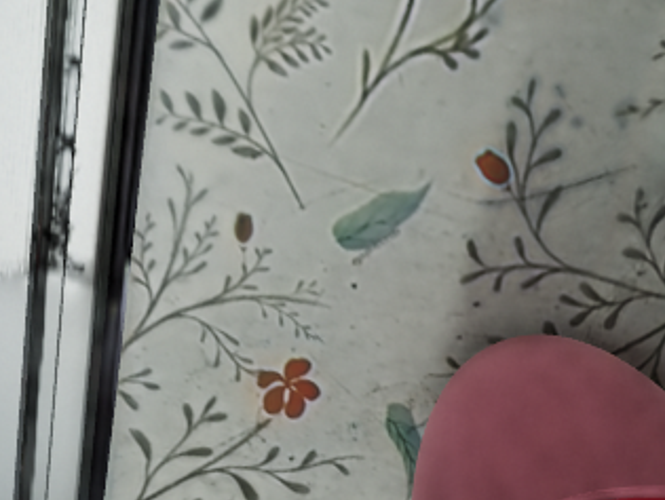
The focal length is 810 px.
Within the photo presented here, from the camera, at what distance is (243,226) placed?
0.228 m

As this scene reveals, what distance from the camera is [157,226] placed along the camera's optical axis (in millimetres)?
230

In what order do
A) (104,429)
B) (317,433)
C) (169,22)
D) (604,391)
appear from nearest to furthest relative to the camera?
(604,391), (169,22), (317,433), (104,429)

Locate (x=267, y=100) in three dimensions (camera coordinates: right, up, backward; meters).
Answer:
(-0.018, 0.040, -0.219)

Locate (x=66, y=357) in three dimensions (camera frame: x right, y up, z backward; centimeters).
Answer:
(-7.9, -3.2, -24.3)

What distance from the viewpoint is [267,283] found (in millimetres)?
232

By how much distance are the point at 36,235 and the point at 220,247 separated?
5.4 cm

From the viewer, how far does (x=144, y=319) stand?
237 mm

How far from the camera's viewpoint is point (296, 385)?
0.784ft

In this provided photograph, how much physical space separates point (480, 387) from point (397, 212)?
5.8 cm

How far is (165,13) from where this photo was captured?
0.708 ft

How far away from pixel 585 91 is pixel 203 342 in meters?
0.127

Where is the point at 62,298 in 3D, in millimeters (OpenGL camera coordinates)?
(-79, -14, -239)

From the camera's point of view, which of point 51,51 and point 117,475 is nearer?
point 51,51

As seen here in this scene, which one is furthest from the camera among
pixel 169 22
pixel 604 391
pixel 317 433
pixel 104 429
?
pixel 104 429

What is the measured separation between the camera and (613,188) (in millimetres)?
218

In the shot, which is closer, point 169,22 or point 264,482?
point 169,22

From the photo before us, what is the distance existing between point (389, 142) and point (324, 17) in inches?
1.46

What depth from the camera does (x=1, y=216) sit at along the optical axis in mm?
233

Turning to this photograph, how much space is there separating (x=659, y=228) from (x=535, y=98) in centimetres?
5.0

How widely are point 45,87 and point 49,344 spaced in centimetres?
7.8

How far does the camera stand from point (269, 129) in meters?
0.221

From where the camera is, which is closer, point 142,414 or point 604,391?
point 604,391
